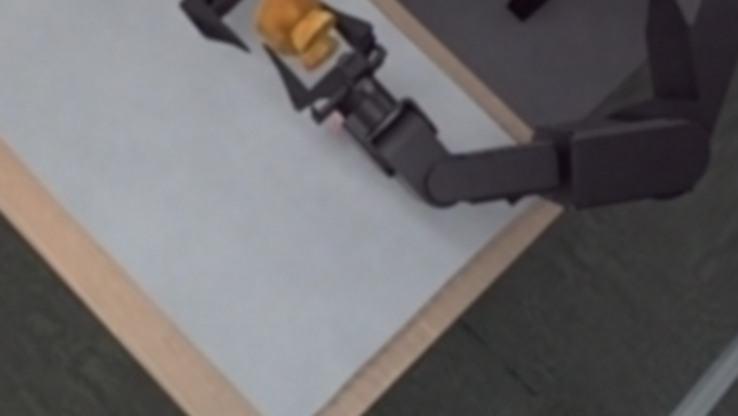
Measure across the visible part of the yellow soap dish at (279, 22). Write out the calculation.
Real span ≈ 6.8 cm
Edges: (273, 50), (320, 3)
Span in the image = √((320 - 273)² + (50 - 3)²) = 66 px
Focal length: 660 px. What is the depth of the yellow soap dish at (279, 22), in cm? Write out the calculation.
Distance = focal length × real span / span in the image = 660 × 6.8 / 66 = 68.0 cm
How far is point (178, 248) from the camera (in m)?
0.843
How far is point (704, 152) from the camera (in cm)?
72.6
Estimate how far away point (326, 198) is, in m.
0.874
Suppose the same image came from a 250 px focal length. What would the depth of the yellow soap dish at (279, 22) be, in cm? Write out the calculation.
Distance = focal length × real span / span in the image = 250 × 6.8 / 66 = 25.8 cm
